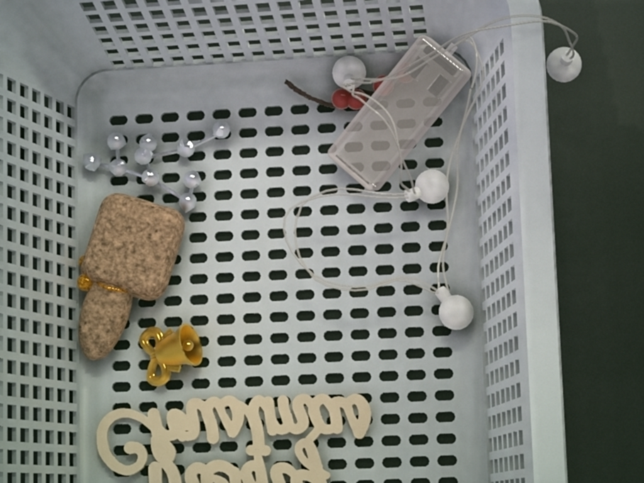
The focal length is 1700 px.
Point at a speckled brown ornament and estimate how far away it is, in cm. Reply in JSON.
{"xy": [137, 255], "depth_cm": 83.4}
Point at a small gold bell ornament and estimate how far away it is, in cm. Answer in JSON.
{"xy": [183, 351], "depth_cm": 82.5}
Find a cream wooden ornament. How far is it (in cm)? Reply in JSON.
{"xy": [178, 421], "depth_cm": 83.6}
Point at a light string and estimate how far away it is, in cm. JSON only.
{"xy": [345, 76], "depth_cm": 83.6}
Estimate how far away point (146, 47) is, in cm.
87.6
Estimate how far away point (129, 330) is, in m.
0.850
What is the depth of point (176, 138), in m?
0.866
